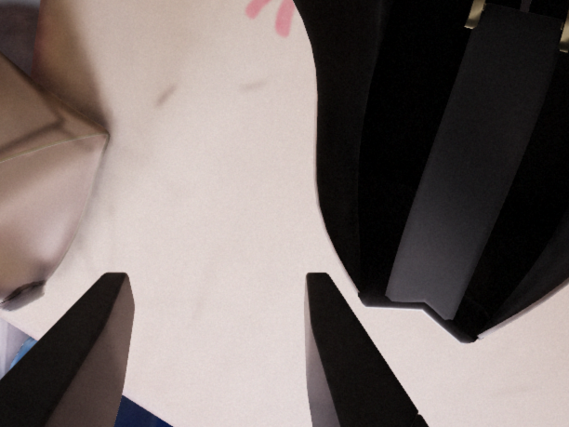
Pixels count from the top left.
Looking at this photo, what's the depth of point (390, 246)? 0.228 metres
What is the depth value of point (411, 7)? 0.258 metres
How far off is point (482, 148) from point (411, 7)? 0.127 metres
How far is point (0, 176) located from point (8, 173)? 0.005 metres
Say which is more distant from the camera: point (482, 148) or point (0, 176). Point (0, 176)
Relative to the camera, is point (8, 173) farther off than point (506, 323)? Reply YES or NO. YES
